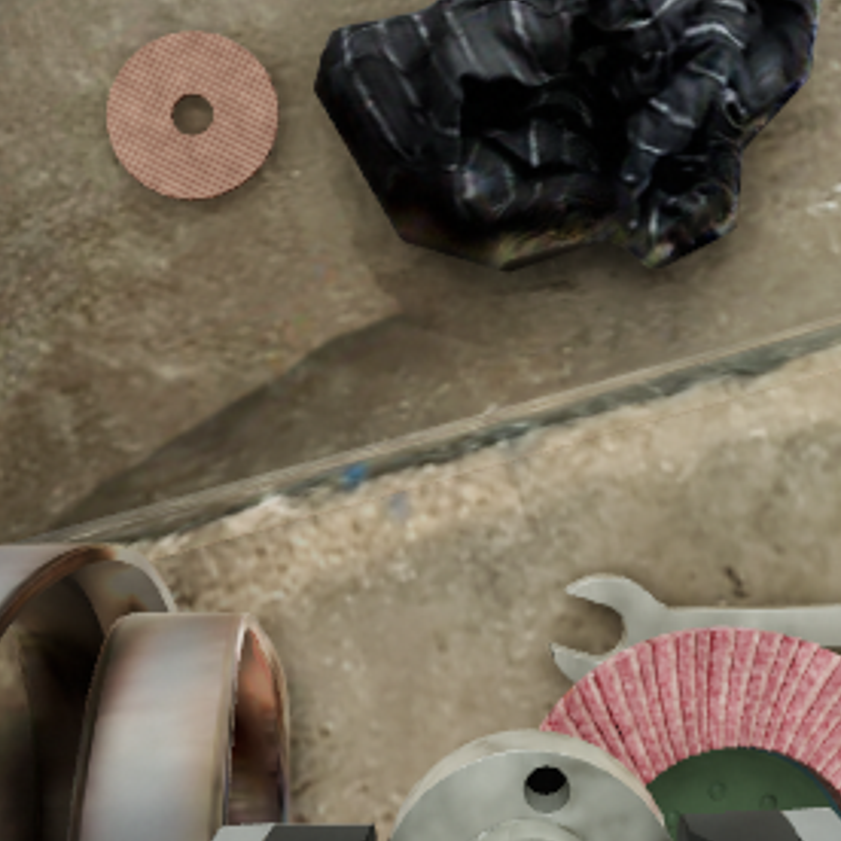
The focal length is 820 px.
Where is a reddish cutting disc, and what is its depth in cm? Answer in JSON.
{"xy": [245, 114], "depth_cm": 30.5}
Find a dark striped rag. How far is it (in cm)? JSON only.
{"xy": [623, 138], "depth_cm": 26.8}
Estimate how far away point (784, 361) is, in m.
0.266
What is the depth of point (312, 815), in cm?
25.2
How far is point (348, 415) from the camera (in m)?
0.300
